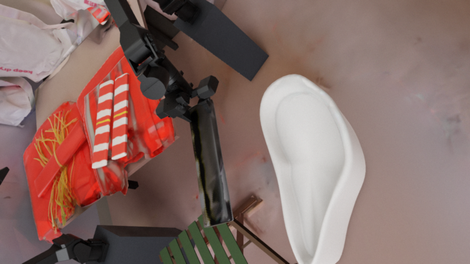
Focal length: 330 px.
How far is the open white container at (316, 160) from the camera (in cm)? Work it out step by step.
Physical size: about 59.9 cm
Endpoints: (296, 74), (340, 257)
Size in pixels = sqrt((340 - 296)^2 + (257 - 74)^2) = 188 px
Depth = focal length * physical size / size in pixels = 330 * 59.9 / 188 = 105.1 cm
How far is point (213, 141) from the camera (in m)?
0.859
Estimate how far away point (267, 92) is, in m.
1.148
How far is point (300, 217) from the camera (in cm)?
103.7
